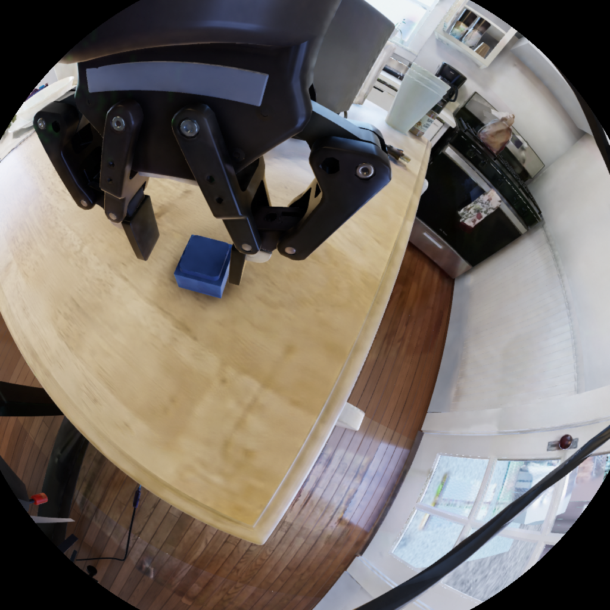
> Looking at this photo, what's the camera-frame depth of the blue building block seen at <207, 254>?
13.7 centimetres
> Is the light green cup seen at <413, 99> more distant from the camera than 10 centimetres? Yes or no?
yes
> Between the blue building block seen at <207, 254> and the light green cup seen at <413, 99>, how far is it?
48.8 centimetres
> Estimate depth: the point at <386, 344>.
127.9 centimetres
